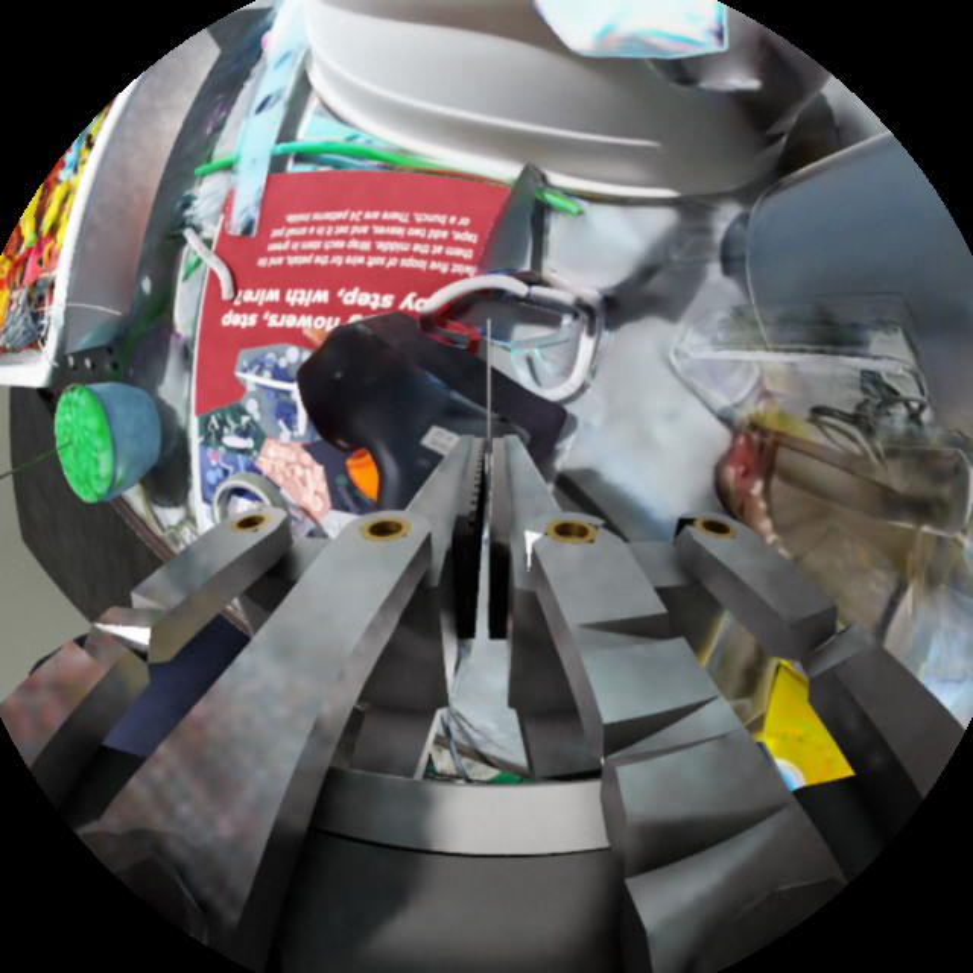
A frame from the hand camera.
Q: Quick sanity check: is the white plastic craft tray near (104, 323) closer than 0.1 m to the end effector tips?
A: No.
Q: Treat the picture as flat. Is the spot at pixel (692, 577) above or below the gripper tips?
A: Below.
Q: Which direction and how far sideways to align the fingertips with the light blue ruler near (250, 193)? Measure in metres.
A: 0.126 left
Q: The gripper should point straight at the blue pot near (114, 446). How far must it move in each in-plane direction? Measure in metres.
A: 0.209 left, 0.010 up
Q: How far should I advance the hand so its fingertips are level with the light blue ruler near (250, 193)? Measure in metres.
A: 0.058
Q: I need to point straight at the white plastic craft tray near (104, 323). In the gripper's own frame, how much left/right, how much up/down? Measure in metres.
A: 0.243 left, 0.087 up
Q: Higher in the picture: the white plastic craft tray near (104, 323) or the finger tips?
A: The white plastic craft tray near (104, 323).
